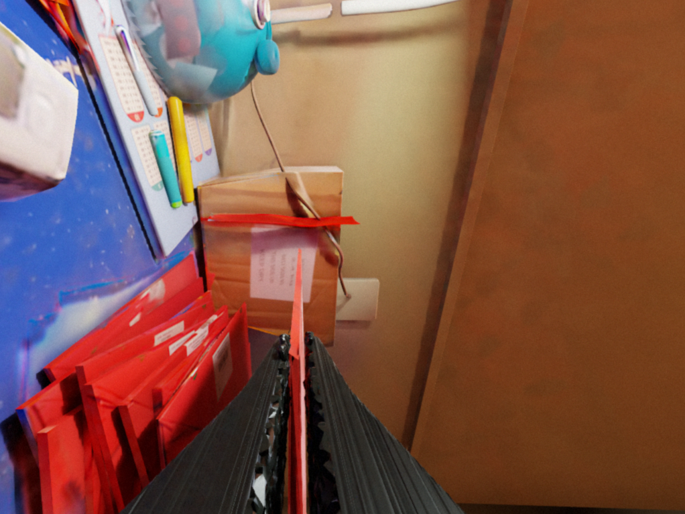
**Question:** From the wrist camera view, how far is the flat red paper bag @ (155, 336) from the fingertips? Round it. Tell me briefly.
**Answer:** Right now, the flat red paper bag @ (155, 336) is 17 cm from the gripper tips.

